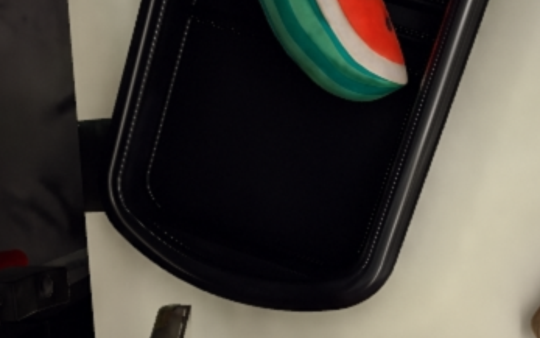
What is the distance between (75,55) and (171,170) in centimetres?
8.1

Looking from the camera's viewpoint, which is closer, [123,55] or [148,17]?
[148,17]

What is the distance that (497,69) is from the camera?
32.1 cm

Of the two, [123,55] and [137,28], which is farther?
[123,55]

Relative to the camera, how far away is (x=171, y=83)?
0.350 meters

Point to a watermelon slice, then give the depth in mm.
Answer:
[315, 24], 289 mm

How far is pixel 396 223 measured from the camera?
0.999ft

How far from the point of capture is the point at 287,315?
350 millimetres

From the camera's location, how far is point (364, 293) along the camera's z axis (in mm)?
311

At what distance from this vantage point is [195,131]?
1.147ft

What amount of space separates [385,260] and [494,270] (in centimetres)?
6.2

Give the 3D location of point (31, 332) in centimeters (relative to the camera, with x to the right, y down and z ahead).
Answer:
(-20.2, 13.9, 55.3)

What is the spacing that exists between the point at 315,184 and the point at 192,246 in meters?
0.070

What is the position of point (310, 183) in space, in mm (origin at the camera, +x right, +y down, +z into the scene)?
(21, 7, 340)

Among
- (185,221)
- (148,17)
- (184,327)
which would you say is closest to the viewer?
(184,327)

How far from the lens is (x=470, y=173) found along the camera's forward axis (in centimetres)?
32.7

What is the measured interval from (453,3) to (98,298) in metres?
0.241

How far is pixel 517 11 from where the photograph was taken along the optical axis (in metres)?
0.318
